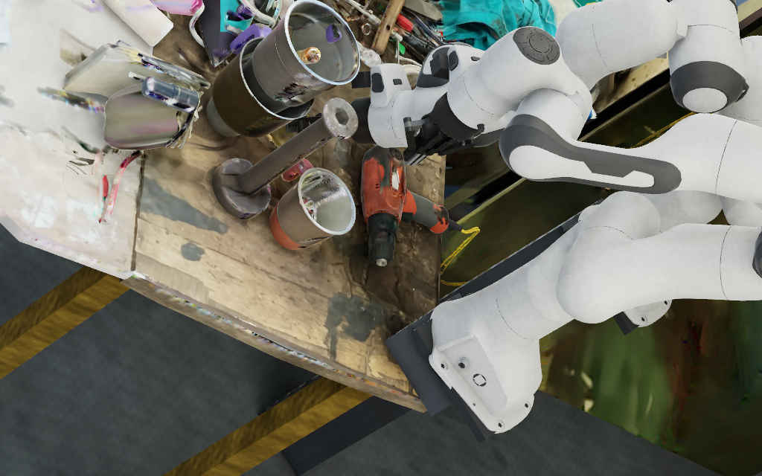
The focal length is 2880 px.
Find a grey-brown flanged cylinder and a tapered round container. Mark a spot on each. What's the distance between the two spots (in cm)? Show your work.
Grey-brown flanged cylinder: pixel (234, 194), depth ≈ 443.4 cm
Tapered round container: pixel (336, 206), depth ≈ 449.7 cm
Difference across the image ≈ 15.8 cm
Depth difference = 449.7 − 443.4 = 6.3 cm
Distance = √(difference across the image² + depth difference²) = √(15.8² + 6.3²) = 17.0 cm
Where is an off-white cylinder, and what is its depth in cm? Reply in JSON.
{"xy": [151, 30], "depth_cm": 446.6}
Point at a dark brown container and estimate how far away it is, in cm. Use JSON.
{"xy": [234, 111], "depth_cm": 442.9}
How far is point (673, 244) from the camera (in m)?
4.22
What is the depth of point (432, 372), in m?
4.50
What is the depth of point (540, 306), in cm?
435.8
